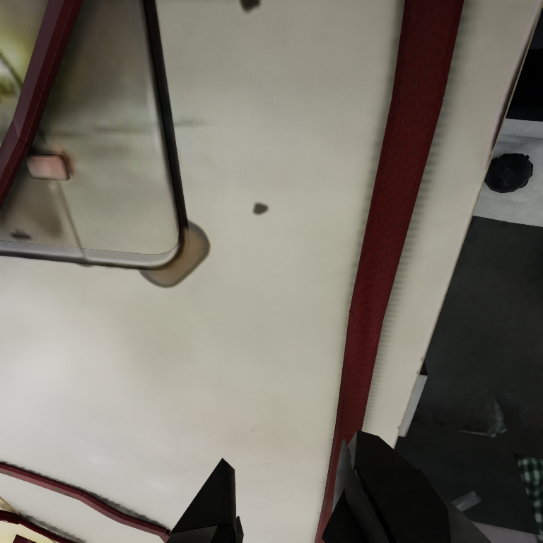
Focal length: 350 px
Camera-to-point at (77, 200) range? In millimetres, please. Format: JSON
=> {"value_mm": 155}
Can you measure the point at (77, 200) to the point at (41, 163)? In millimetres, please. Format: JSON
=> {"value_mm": 19}
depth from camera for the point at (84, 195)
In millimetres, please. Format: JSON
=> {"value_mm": 153}
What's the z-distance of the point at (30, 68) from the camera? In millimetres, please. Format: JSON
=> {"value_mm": 124}
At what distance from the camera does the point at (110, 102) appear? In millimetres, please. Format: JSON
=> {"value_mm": 129}
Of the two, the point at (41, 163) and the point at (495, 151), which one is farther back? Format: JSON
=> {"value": "point at (495, 151)"}
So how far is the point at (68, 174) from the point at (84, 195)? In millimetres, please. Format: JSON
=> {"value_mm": 10}
